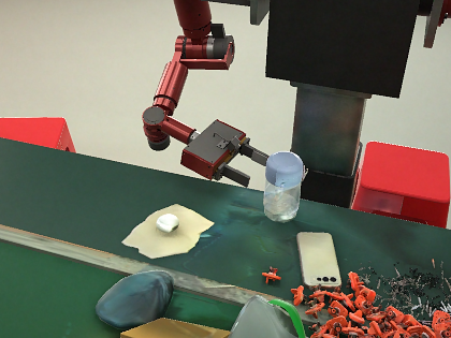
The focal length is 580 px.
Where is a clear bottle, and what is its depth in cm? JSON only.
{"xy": [289, 197], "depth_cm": 123.4}
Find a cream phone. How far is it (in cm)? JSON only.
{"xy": [321, 259], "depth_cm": 117.3}
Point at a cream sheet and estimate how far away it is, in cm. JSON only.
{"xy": [144, 240], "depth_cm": 123.9}
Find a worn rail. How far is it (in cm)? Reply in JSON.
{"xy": [72, 250], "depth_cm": 122.3}
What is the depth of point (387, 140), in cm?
280.5
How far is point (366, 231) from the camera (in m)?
1.251
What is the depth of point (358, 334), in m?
1.013
